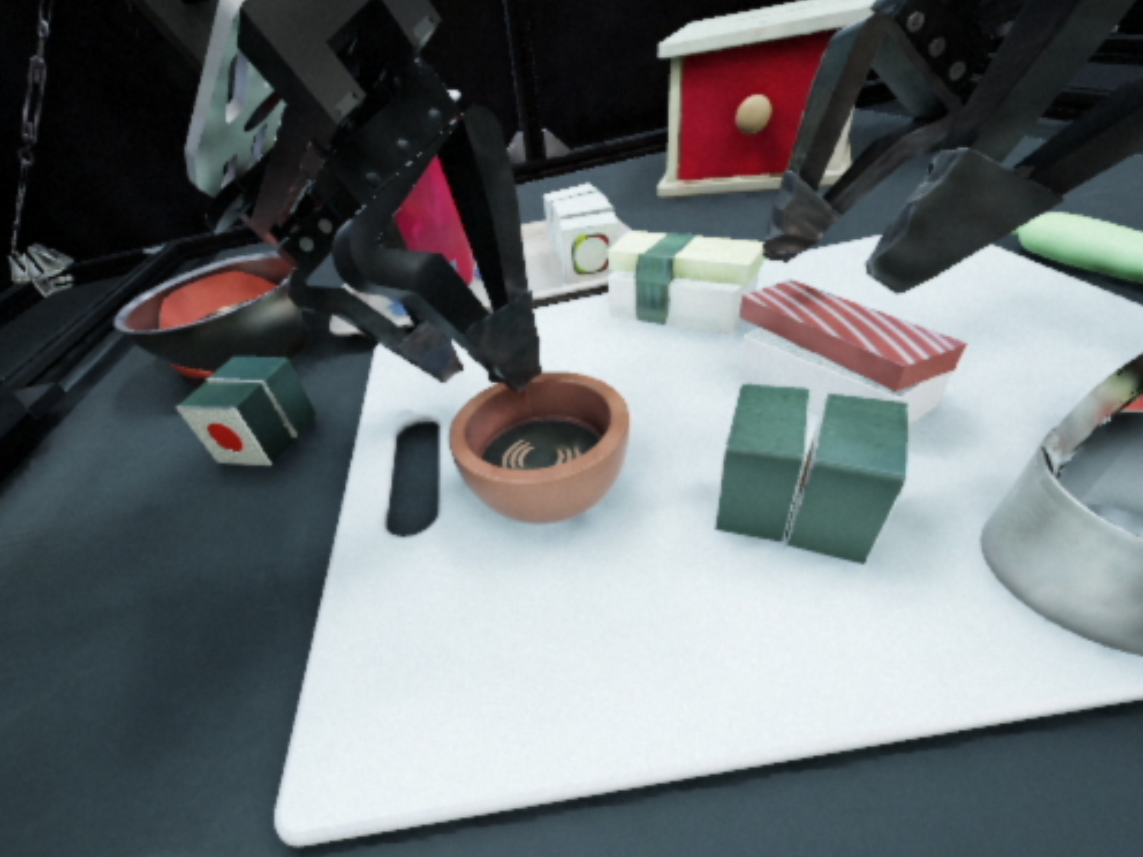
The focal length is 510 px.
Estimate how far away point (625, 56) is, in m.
0.537
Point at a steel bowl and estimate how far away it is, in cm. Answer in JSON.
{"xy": [220, 335], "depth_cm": 30.1}
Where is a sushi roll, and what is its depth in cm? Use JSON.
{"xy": [844, 478], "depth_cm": 13.7}
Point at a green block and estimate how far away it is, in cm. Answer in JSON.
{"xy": [268, 376], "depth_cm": 25.3}
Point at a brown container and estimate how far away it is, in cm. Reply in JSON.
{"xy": [558, 448], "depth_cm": 20.1}
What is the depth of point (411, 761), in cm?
13.7
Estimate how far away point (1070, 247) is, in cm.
25.6
